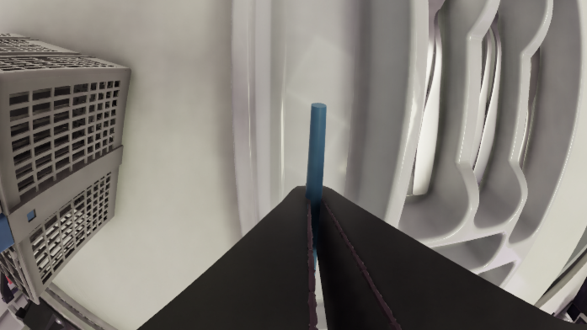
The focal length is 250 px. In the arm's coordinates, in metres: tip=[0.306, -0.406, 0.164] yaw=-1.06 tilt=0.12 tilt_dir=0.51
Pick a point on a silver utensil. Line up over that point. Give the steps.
Silver utensil: at (424, 148)
Where the gripper would land: (297, 131)
Offset right in the picture ~ 0.094 m
Offset up in the picture ~ -0.010 m
Picture right, in the arm's axes = (cos(yaw), sin(yaw)) = (cos(-1.06), sin(-1.06)) = (0.489, -0.872)
Picture up, in the arm's axes = (-sin(yaw), cos(yaw)) = (0.872, 0.489)
Move = offset right * picture right + offset up * picture up = 0.094 * (0.489, -0.872) + (-0.010) * (0.872, 0.489) = (0.037, -0.087) m
Target = tip + move = (0.306, -0.406) + (0.037, -0.087) = (0.343, -0.493) m
Length of the move = sqrt(0.037**2 + (-0.087)**2) = 0.095 m
Lined up before moving (within 0.02 m)? 0.095 >= 0.02, so no
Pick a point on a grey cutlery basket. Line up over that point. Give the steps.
Grey cutlery basket: at (26, 183)
Where the gripper would land: (297, 131)
Offset right in the picture ~ -0.160 m
Offset up in the picture ~ -0.010 m
Picture right, in the arm's axes = (cos(yaw), sin(yaw)) = (cos(-1.06), sin(-1.06)) = (0.489, -0.872)
Picture up, in the arm's axes = (-sin(yaw), cos(yaw)) = (0.872, 0.489)
Move = offset right * picture right + offset up * picture up = -0.160 * (0.489, -0.872) + (-0.010) * (0.872, 0.489) = (-0.087, 0.135) m
Target = tip + move = (0.306, -0.406) + (-0.087, 0.135) = (0.219, -0.271) m
Length of the move = sqrt((-0.087)**2 + 0.135**2) = 0.161 m
Lined up before moving (within 0.02 m)? 0.161 >= 0.02, so no
